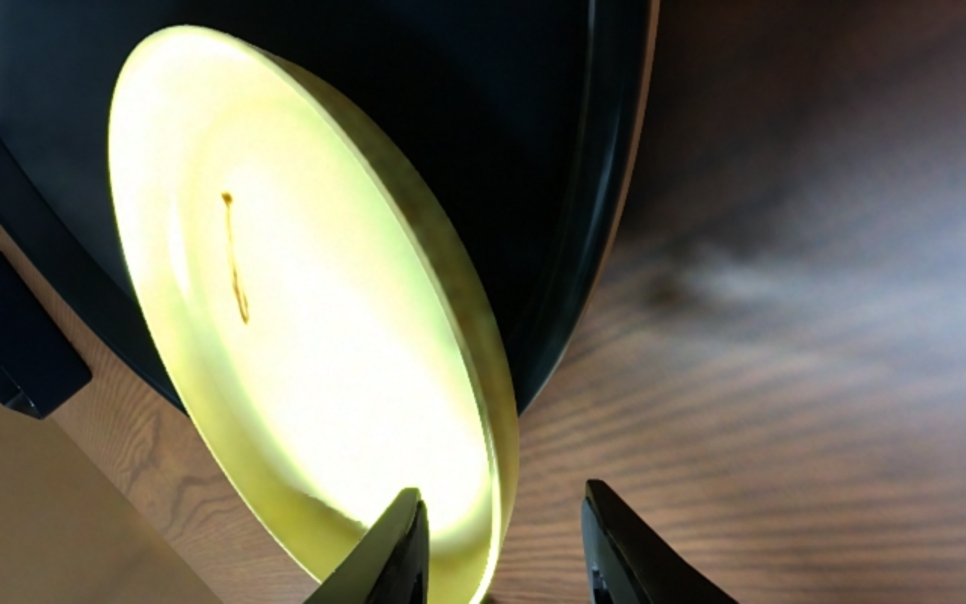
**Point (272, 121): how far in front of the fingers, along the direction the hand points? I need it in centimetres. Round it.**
7 centimetres

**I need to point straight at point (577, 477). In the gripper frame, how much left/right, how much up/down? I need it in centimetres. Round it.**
3 centimetres to the right, 4 centimetres down

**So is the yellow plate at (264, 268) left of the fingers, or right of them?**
left

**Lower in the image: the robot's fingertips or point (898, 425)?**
the robot's fingertips

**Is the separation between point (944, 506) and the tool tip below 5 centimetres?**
no

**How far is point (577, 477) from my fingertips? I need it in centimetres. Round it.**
7 centimetres

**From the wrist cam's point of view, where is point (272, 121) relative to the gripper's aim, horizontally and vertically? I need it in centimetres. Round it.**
6 centimetres to the left, 7 centimetres up

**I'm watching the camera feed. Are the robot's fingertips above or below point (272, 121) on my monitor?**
below

